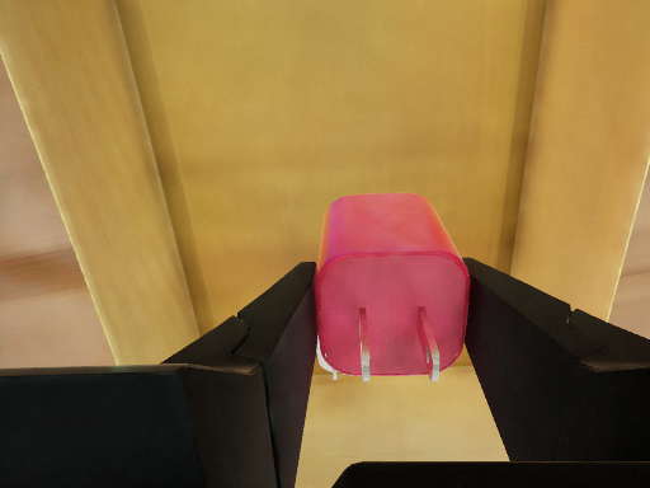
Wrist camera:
Say which is more distant from the camera: the pink red adapter at 378,263 or point 401,122. Answer: point 401,122
For point 400,65 and point 405,350, which is farther from the camera? Answer: point 400,65
I want to know how far point 381,153 is from the camera. In cm, please. Leave out the unit. Answer: 18.8
Could you check if point 561,169 is closer to the camera than 20 centimeters? (yes/no) Answer: yes
So how far away from us is point 554,130 in this picture, in cm? Leave out the unit. Answer: 16.8
How far off is point 560,184 from whoever took this picture, in cm? Leave out the unit. Answer: 16.7
